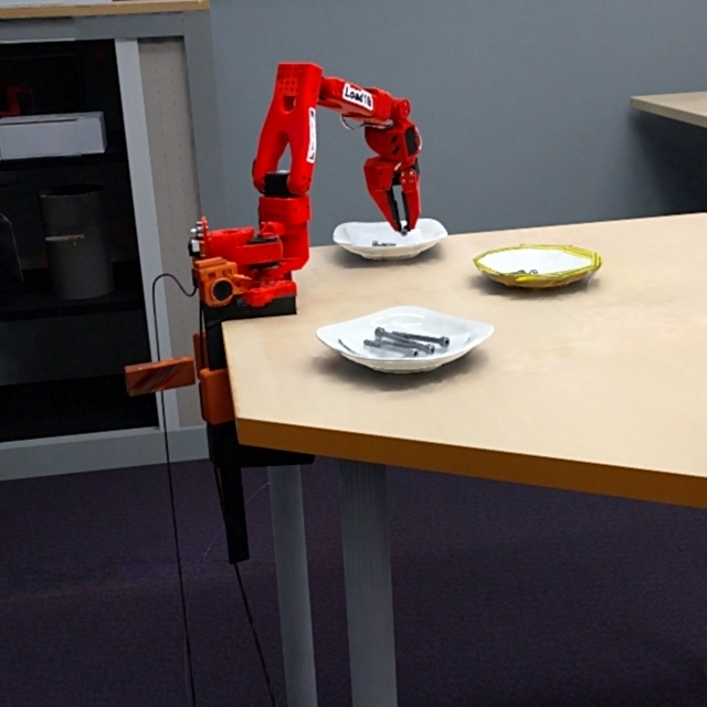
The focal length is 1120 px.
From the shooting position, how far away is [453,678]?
1.796 meters

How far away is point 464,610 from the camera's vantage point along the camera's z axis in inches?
78.19

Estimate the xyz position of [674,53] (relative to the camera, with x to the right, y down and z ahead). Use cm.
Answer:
(86.4, -80.7, 300.9)

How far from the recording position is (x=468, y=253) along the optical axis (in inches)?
56.86

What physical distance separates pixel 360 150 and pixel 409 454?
2167 millimetres

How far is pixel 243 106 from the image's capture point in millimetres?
2882

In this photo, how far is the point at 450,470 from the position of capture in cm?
87.5

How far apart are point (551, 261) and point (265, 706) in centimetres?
87.2

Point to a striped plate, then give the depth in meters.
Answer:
(574,262), 1.303 meters

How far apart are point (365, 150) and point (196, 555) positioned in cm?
124.2

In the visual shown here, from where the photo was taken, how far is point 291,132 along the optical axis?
122.9 cm

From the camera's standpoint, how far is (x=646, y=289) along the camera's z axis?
1.243m

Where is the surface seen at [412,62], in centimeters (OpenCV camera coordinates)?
(15.4, -75.8, 291.2)

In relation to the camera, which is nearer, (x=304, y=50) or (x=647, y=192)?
(x=304, y=50)

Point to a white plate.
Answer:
[435, 234]

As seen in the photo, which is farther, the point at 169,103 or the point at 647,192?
the point at 647,192

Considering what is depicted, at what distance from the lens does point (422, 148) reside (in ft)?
9.797

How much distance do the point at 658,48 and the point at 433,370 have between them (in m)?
2.265

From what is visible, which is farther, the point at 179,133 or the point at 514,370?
the point at 179,133
